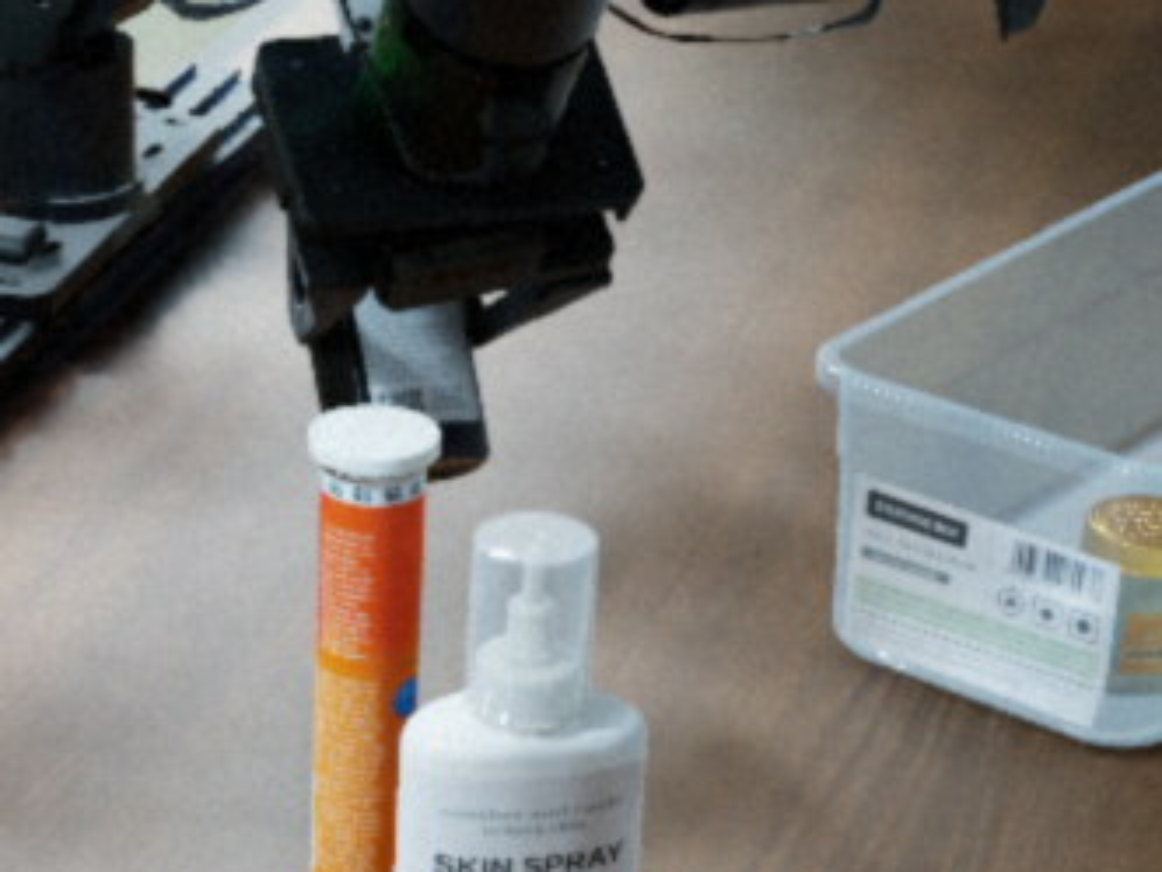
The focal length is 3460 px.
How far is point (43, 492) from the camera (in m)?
1.18
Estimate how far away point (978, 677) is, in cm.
103.9
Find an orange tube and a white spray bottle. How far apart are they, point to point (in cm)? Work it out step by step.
Orange tube: at (355, 555), depth: about 89.8 cm
White spray bottle: at (519, 831), depth: about 84.6 cm
Gap in the image plane: about 8.1 cm
Depth gap = 89.8 - 84.6 = 5.2 cm
Total distance = sqrt(gap in the image plane^2 + depth gap^2) = sqrt(8.1^2 + 5.2^2) = 9.6 cm
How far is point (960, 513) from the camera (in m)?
1.02
